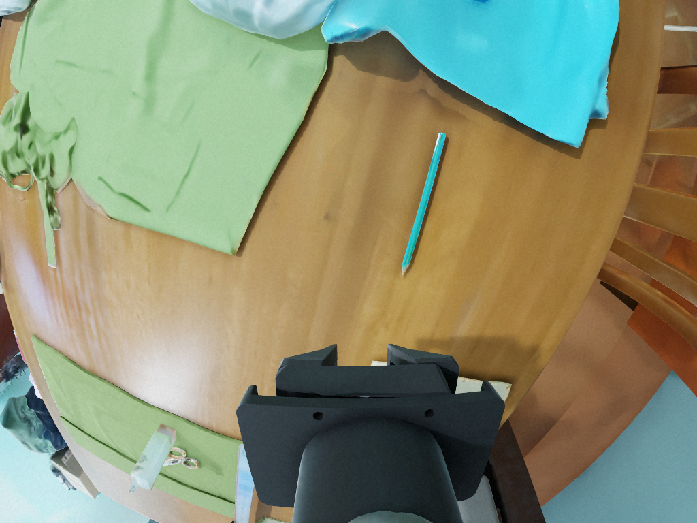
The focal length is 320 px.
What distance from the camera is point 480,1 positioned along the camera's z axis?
0.613 ft

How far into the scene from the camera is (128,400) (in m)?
0.40

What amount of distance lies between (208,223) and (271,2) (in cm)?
19.8

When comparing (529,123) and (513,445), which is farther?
(513,445)

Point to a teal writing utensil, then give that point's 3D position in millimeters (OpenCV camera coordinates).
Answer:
(433, 167), at (70, -77, 251)

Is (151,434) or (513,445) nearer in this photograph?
(151,434)

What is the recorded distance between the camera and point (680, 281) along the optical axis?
298mm

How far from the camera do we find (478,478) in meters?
0.11

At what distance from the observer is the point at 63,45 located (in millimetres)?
203

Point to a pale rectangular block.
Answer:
[159,455]

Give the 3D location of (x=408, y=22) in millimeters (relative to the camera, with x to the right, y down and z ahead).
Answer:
(44, -176, 189)

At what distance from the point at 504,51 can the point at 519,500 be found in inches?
29.51

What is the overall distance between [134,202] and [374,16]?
0.906 ft

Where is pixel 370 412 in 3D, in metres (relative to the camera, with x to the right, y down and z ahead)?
(0.008, 0.053, 0.105)

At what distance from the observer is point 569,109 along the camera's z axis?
0.685 ft

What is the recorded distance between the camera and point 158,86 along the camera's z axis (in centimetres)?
23.0

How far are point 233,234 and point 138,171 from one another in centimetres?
12.1

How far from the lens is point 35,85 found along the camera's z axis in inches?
8.61

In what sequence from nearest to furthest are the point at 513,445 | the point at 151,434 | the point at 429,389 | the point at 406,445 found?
the point at 406,445 < the point at 429,389 < the point at 151,434 < the point at 513,445
